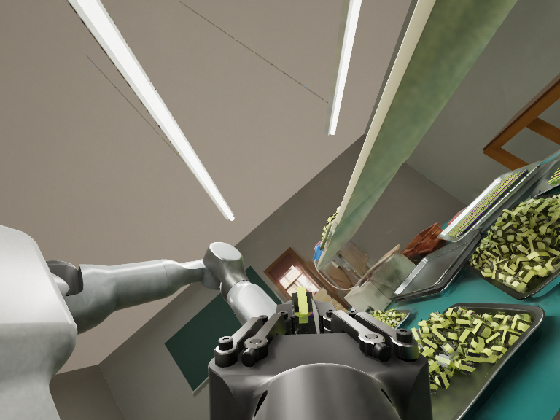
How far does the camera sit from the empty steel tray at (442,258)?
=> approx. 37 inches
How far does the camera sit from the spot at (336,84)?
=> approx. 43 inches
How far does the camera sit from the spot at (36,270)?
=> approx. 12 inches
